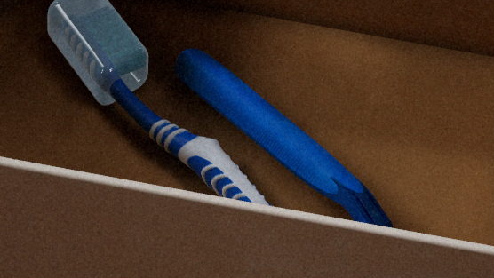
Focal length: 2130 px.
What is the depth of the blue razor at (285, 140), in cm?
67.3
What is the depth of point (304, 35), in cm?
71.0
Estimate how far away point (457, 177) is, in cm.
66.7
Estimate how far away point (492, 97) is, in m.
0.694
